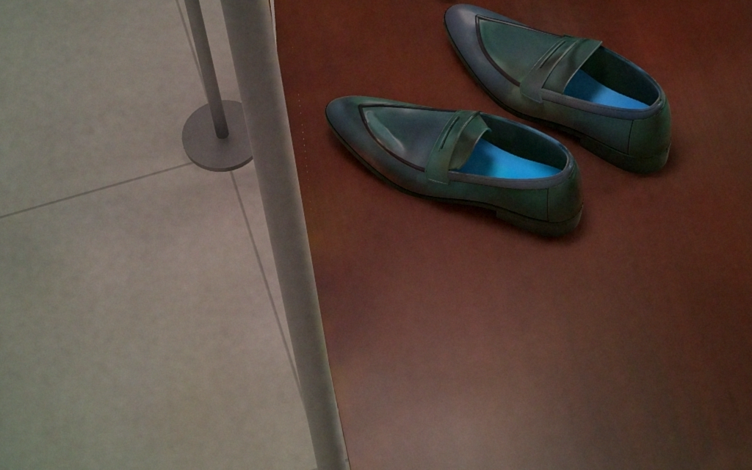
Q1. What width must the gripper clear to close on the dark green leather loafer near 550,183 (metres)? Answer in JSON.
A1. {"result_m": 0.11}

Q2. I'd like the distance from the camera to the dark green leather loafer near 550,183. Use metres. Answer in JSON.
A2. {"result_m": 1.70}

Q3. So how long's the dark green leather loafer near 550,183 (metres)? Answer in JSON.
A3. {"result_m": 0.31}

